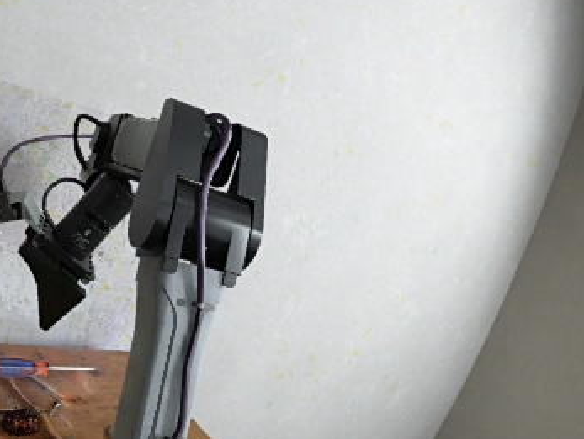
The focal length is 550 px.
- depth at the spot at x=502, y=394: 78 in.
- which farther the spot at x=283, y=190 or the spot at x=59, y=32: The spot at x=283, y=190.
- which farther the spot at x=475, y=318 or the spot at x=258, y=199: The spot at x=475, y=318.
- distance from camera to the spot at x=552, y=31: 66 in.
